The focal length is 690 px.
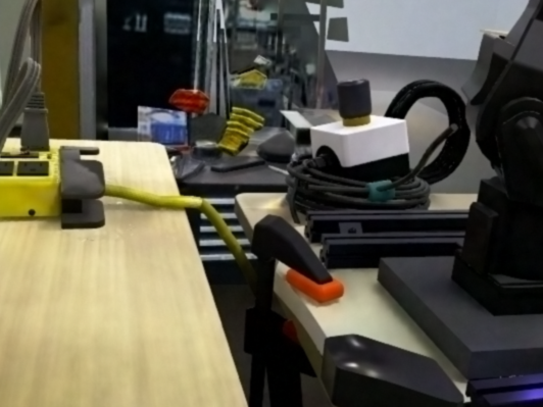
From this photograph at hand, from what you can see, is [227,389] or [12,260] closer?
[227,389]

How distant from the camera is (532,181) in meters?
0.406

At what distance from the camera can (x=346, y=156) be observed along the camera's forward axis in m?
0.683

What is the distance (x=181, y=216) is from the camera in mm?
636

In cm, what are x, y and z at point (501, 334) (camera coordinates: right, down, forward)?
(13.9, 7.9, 41.4)

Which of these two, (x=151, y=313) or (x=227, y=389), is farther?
(x=151, y=313)

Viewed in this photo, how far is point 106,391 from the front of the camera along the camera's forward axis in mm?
362

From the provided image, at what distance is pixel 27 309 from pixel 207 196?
191.1cm

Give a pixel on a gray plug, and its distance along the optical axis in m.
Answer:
(33,110), 0.653 m

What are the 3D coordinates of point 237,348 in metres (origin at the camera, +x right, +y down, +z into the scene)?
(-0.101, 0.427, 2.036)

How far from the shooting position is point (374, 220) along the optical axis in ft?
1.960

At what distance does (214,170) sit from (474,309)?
2014mm

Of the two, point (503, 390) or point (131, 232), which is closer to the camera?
point (503, 390)

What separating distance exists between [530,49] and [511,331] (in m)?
0.168

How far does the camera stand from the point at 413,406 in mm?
334

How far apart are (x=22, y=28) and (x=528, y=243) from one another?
0.451 m

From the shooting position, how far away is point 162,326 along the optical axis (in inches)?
17.06

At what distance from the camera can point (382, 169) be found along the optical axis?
703 mm
